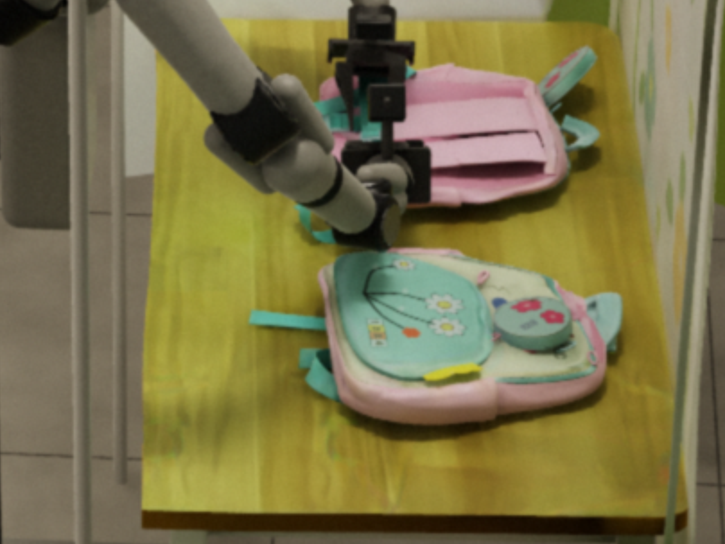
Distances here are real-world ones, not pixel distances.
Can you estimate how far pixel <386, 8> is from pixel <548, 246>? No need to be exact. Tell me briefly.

It comes to 1 foot.

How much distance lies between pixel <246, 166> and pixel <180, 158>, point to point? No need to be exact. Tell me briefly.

Just about 2 feet.

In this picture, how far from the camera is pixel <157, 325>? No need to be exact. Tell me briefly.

That's 15 feet.

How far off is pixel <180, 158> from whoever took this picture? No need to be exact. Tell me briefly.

16 feet from the camera.

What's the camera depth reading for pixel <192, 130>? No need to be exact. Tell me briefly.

16 feet or so.

